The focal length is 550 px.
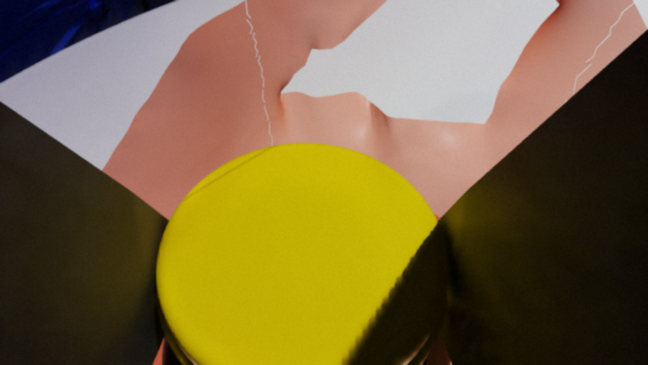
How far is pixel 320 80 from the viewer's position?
1.070 ft

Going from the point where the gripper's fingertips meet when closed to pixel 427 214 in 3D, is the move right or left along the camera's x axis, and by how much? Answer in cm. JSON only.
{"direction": "right", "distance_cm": 1.8}

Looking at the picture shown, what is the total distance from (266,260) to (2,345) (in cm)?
3.4

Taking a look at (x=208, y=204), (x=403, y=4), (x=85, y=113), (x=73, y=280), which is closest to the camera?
(x=73, y=280)

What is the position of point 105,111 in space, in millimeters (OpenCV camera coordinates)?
(-123, -40, 312)

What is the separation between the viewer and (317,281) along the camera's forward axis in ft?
0.226

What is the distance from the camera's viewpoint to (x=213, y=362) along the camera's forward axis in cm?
6.4

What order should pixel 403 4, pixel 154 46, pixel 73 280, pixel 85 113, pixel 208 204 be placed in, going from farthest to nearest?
pixel 403 4
pixel 154 46
pixel 85 113
pixel 208 204
pixel 73 280

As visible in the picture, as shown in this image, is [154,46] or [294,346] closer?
[294,346]

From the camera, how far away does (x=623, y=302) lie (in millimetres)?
34

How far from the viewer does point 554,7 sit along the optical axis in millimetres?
369

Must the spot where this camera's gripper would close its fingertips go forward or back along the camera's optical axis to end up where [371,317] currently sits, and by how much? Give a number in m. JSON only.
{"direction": "back", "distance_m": 0.017}

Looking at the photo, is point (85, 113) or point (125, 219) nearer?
point (125, 219)

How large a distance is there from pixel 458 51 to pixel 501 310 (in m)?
0.310

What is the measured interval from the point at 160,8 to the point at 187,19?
2.4cm

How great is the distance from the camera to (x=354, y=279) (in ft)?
0.228

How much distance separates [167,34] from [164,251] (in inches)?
12.23

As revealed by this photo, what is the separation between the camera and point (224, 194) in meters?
0.078

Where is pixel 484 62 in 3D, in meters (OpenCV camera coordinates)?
(0.097, -0.073, 0.335)

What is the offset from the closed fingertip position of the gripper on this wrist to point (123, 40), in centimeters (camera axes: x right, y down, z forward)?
(-12.3, -10.0, 26.7)

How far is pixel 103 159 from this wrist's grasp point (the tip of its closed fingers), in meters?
0.236

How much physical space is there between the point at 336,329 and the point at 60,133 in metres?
0.281

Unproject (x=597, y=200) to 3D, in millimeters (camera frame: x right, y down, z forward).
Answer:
(18, 1, 36)

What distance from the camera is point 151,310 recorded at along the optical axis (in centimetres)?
7.1

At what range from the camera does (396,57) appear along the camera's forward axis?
0.338 m

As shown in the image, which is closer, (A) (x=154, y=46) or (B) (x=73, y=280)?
(B) (x=73, y=280)
